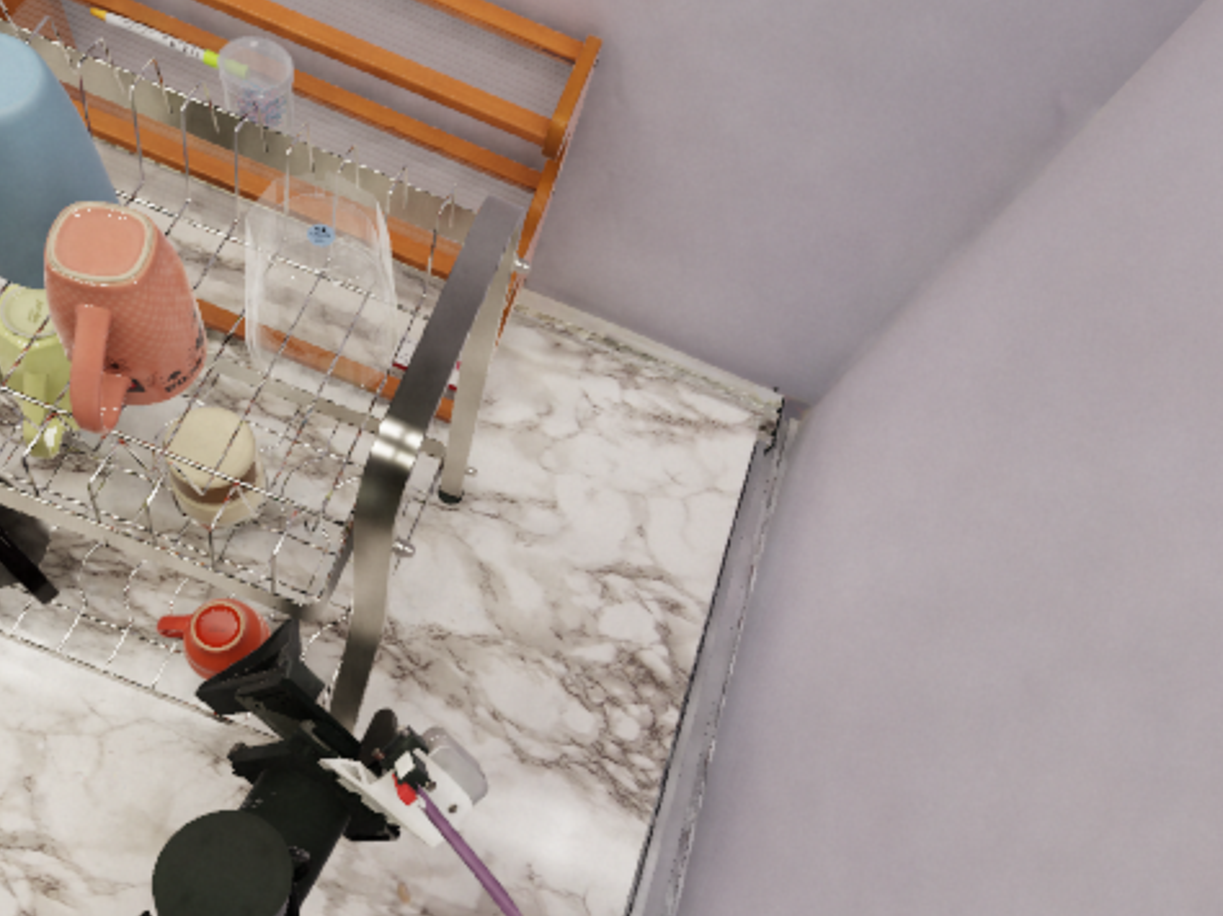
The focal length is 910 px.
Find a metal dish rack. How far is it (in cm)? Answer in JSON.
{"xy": [468, 328], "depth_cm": 43.2}
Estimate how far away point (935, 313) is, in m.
0.753
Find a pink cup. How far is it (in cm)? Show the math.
Location: (127, 344)
Opposite edges: (100, 201), (146, 404)
Size in the image = √((146 − 100)² + (404 − 201)²) = 208 px
Physical size ≈ 10.0 cm
Depth = focal length × physical size ÷ size in the image = 910 × 10.0 ÷ 208 = 43.8 cm
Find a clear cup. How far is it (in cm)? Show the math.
Location: (318, 347)
Opposite edges: (322, 181), (322, 399)
Size in the image = 399 − 181 = 218 px
Physical size ≈ 11.0 cm
Depth = focal length × physical size ÷ size in the image = 910 × 11.0 ÷ 218 = 45.9 cm
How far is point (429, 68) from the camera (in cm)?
64.9
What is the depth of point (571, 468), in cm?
89.1
